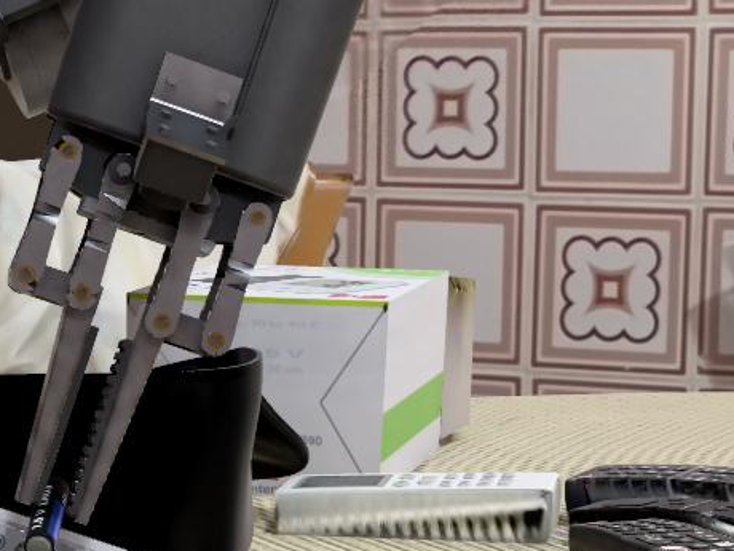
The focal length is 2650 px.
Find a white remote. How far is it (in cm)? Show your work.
Pixel: (297, 507)
Endpoints: (274, 507), (559, 507)
Size in pixels = 559 - 274 = 285 px
True size ~ 12.6 cm
Depth = focal length * true size / size in pixels = 2650 * 12.6 / 285 = 117.2 cm
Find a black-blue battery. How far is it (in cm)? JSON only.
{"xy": [56, 489], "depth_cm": 90.7}
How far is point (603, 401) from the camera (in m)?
1.607
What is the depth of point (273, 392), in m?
1.269
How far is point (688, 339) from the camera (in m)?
2.299
